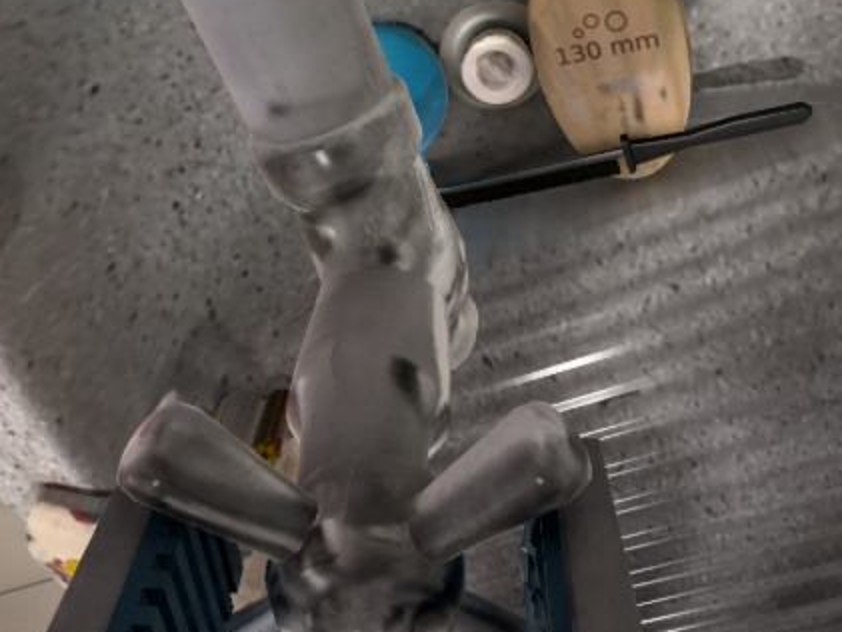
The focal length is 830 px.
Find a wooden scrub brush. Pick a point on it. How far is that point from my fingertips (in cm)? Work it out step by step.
Where the fingertips would meet: at (373, 508), depth: about 10.5 cm
Wooden scrub brush: at (623, 61), depth: about 38.0 cm
Ahead = object depth - fingertip depth = 38.0 - 10.5 = 27.5 cm
Right of the fingertips: about 8.5 cm
Down from the fingertips: about -13.3 cm
Distance = sqrt(ahead^2 + right^2 + down^2) = sqrt(27.5^2 + 8.5^2 + (-13.3)^2) = 31.7 cm
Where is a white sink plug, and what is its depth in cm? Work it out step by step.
Position in the image: (513, 65)
Edge pixels: (472, 92), (521, 42)
Size in pixels = sqrt((521 - 472)^2 + (92 - 42)^2) = 70 px
Real size: about 3.5 cm
Distance = focal length * real size / size in pixels = 830 * 3.5 / 70 = 41.5 cm
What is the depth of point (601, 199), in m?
0.431
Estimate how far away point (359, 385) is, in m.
0.114
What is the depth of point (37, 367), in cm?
33.1
